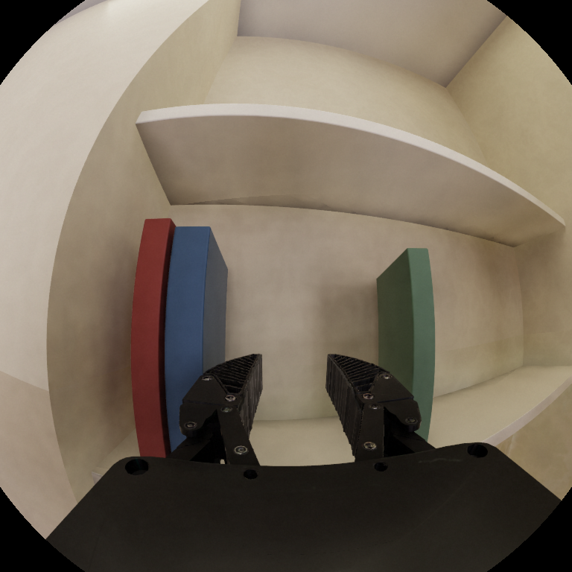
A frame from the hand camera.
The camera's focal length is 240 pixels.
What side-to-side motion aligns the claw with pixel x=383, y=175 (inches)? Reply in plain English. I need to move sideways to line up with pixel x=383, y=175, and the move is 5.1 inches to the right.
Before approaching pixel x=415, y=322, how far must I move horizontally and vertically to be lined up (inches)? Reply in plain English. The planar move that aligns the end effector with pixel x=415, y=322 is 4.8 inches to the right and 0.8 inches up.
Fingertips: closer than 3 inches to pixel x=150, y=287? No.
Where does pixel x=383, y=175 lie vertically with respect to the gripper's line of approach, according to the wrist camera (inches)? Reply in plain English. For the arm to point straight at pixel x=383, y=175, its up/down shift in the gripper's own frame is 8.2 inches up.
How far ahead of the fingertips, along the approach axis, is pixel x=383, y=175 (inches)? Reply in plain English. The remaining forward travel before the fingers are even with pixel x=383, y=175 is 5.6 inches.
